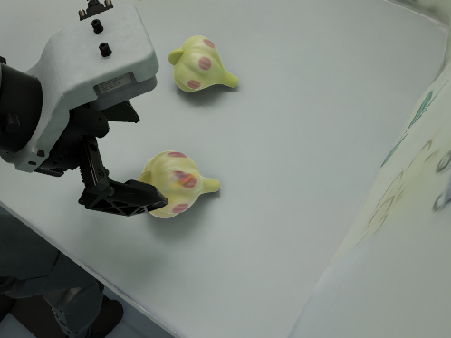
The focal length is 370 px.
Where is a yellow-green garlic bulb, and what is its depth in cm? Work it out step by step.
Location: (201, 61)
Opposite edges: (178, 86), (219, 57)
Size in the image = sqrt((219 - 178)**2 + (86 - 57)**2) = 50 px
Real size ~ 5.5 cm
Depth = focal length * real size / size in the image = 370 * 5.5 / 50 = 40.7 cm
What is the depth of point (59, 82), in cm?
19.9
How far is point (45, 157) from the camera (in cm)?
21.9
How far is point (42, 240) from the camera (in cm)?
48.1
